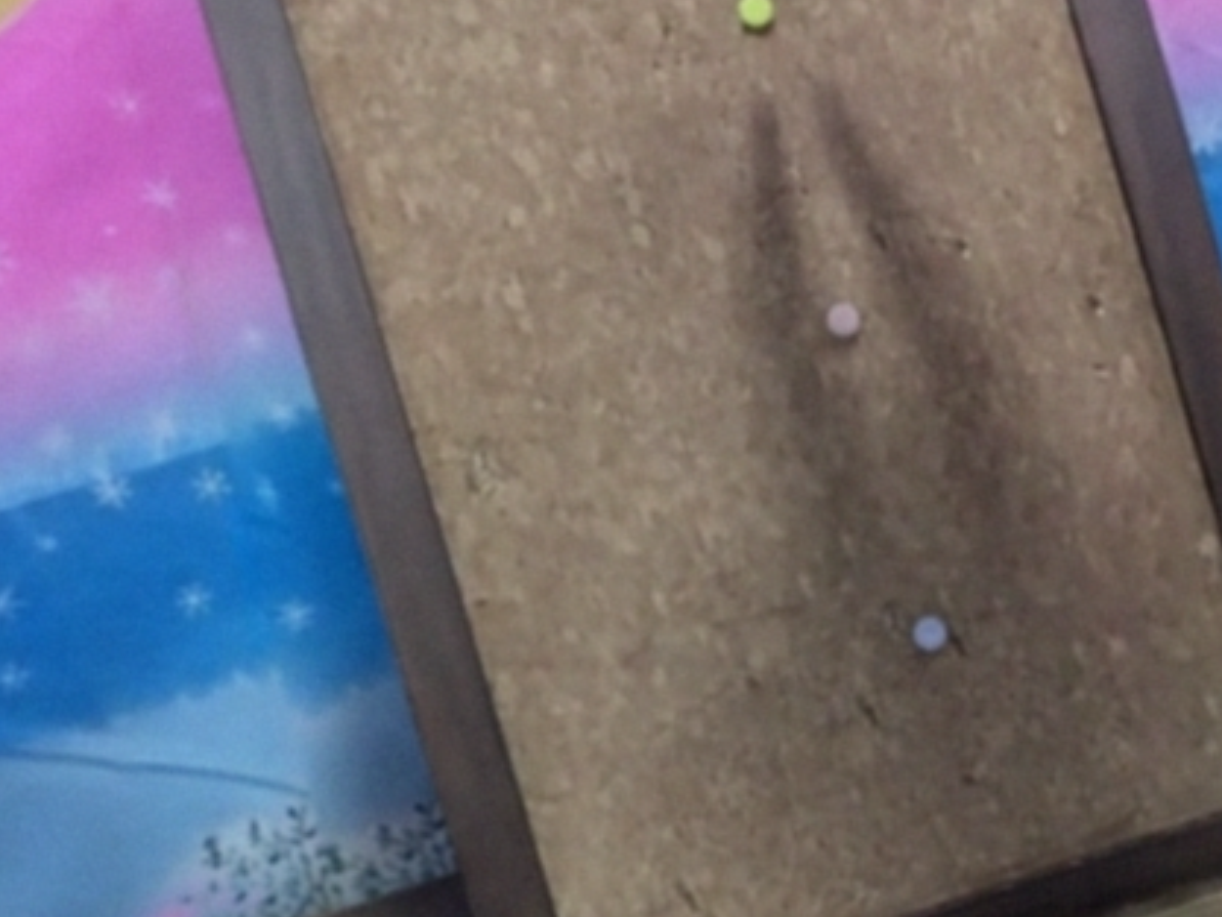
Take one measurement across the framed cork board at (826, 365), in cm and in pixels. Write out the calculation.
Physical size ≈ 30.3 cm
Edge pixels: (349, 507), (1221, 249)
Size in pixels = √((1221 − 349)² + (507 − 249)²) = 909 px
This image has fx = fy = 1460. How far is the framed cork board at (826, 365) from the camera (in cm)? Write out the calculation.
Depth = focal length × physical size ÷ size in pixels = 1460 × 30.3 ÷ 909 = 48.7 cm
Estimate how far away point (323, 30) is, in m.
0.462
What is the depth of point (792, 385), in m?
0.477
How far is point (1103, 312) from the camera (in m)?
0.491
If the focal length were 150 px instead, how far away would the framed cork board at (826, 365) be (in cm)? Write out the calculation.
Depth = focal length × physical size ÷ size in pixels = 150 × 30.3 ÷ 909 = 5.0 cm
